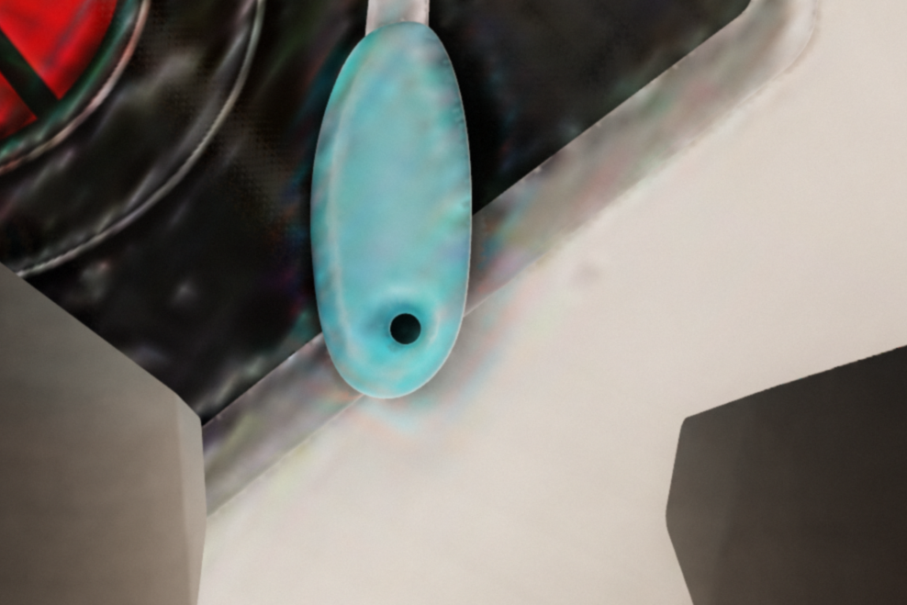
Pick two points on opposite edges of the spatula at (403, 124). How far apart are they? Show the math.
True span ≈ 1.8 cm
Edges: (321, 124), (466, 124)
Span in the image = 466 − 321 = 145 px
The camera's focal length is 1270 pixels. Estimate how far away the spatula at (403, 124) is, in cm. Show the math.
Depth = focal length × true span / span in the image = 1270 × 1.8 / 145 = 15.8 cm
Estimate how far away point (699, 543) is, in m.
0.103
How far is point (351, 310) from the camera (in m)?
0.153
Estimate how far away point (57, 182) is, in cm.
16.5
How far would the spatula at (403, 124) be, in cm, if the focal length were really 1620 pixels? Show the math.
Depth = focal length × true span / span in the image = 1620 × 1.8 / 145 = 20.1 cm
